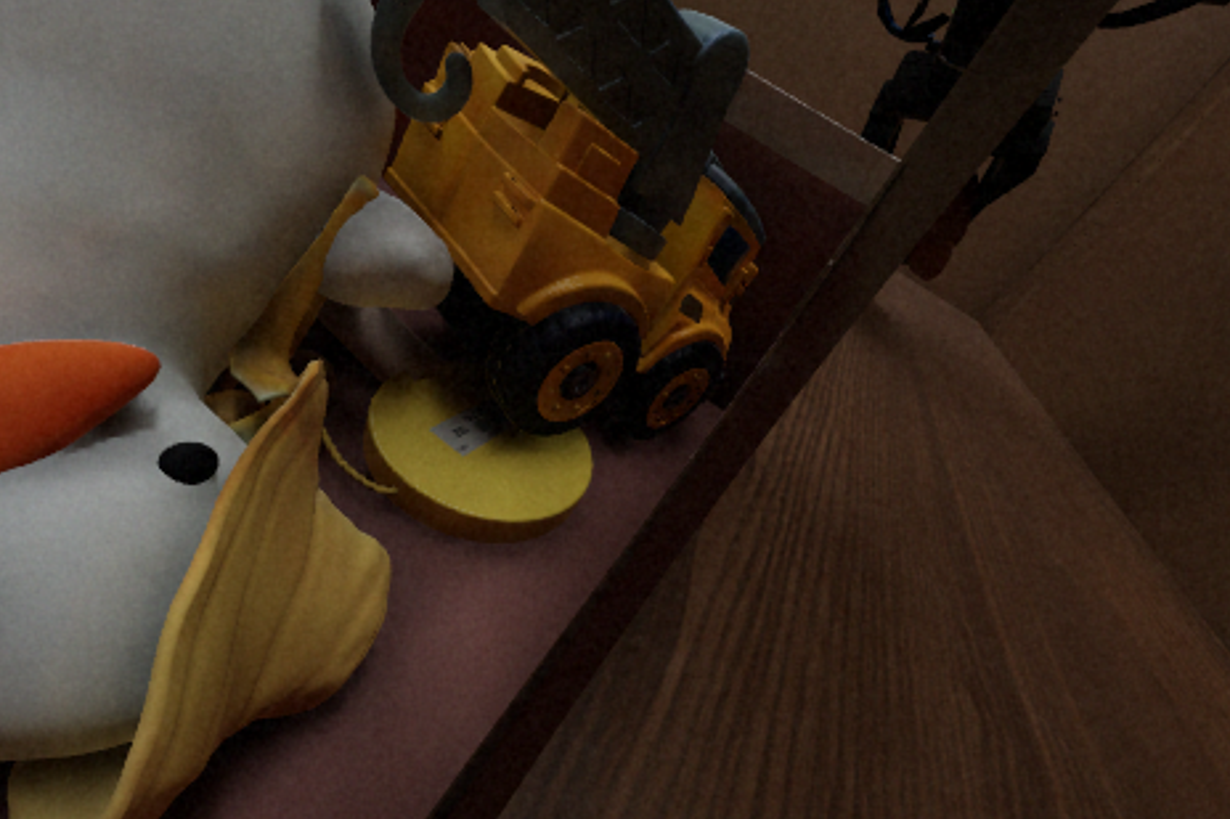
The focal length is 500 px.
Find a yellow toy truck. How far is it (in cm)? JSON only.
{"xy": [544, 255], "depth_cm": 8.6}
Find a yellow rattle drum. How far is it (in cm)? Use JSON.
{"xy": [451, 454], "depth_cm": 10.0}
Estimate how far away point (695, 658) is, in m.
0.106
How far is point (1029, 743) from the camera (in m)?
0.133
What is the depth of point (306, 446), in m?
0.058
